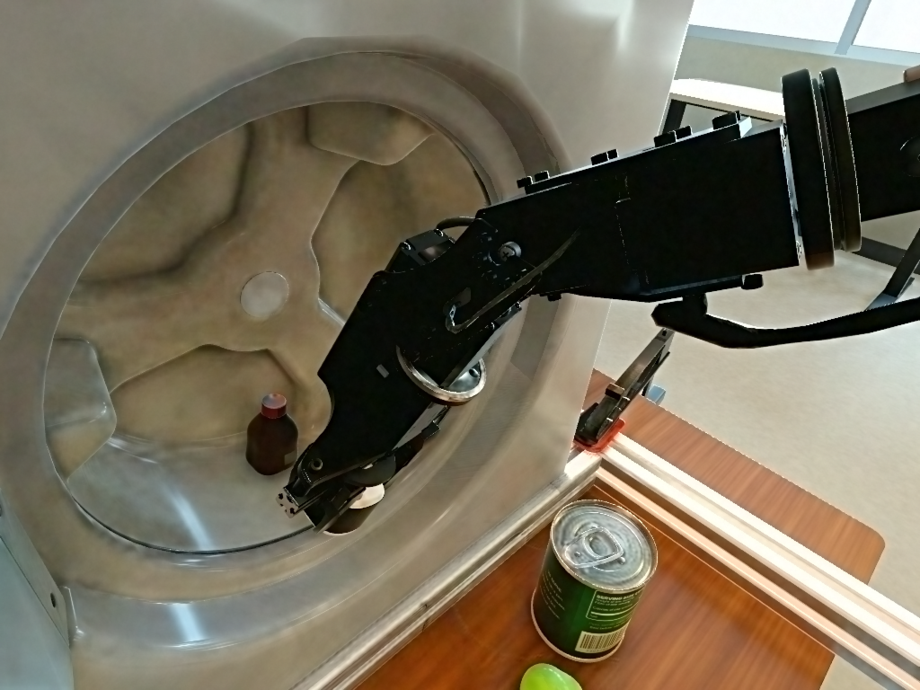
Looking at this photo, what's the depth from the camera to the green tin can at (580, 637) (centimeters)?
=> 35.0 centimetres
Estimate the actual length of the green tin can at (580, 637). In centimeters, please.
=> 10.5 centimetres
